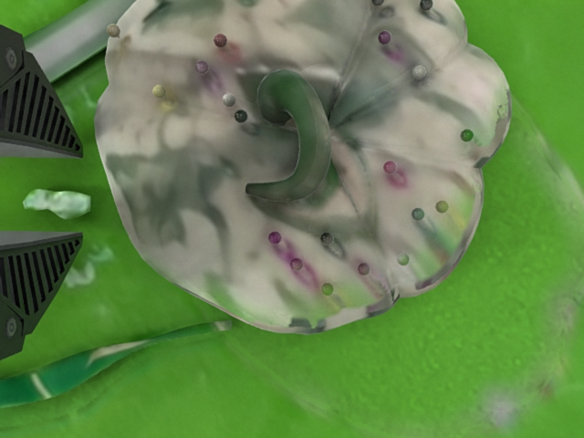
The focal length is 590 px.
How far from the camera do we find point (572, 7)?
221 millimetres

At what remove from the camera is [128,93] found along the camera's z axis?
171 mm

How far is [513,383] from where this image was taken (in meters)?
0.224

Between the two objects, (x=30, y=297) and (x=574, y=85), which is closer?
(x=30, y=297)

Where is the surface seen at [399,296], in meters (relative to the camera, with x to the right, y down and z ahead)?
(0.032, 0.023, 0.179)

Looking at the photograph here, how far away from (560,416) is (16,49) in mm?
222

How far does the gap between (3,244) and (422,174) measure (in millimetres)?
114

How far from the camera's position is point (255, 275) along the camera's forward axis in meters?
0.164

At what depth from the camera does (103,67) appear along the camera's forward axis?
8.47 inches

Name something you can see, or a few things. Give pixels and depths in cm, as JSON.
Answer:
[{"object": "green leaf-print fabric strip", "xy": [51, 383], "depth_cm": 21.2}, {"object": "cream floral pincushion", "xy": [239, 182], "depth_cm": 16.1}, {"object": "pale green scrap", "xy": [53, 202], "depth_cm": 21.1}]

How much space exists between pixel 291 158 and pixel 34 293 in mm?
81

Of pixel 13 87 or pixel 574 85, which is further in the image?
pixel 574 85

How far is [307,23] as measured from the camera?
0.163 m

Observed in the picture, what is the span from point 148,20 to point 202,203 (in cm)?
5.5

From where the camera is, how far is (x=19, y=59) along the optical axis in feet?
0.512

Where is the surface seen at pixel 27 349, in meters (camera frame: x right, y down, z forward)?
(-0.097, 0.048, 0.217)

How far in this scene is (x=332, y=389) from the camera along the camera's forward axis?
22.1cm

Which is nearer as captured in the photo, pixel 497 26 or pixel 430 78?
pixel 430 78
